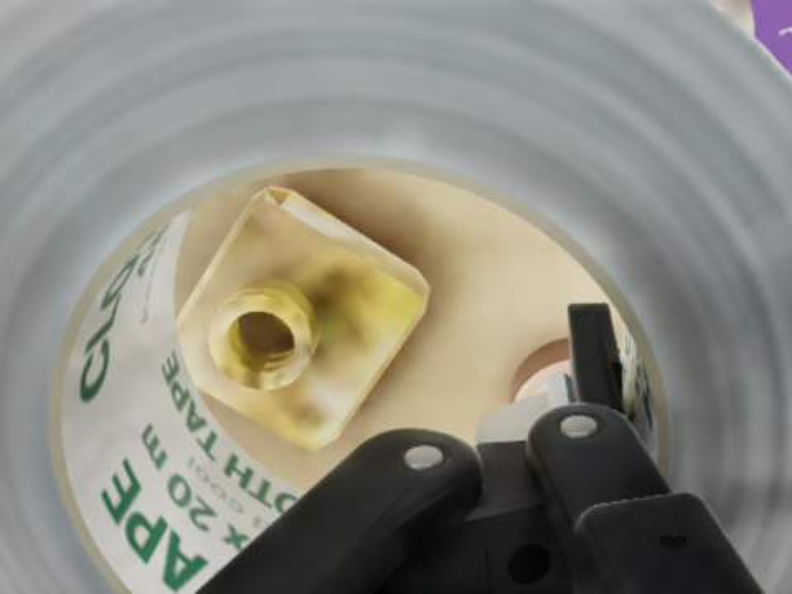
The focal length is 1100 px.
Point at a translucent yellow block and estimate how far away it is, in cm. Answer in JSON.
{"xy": [317, 307], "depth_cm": 26.4}
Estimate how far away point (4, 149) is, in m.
0.123
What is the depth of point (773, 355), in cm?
13.2
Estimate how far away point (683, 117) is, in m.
0.122
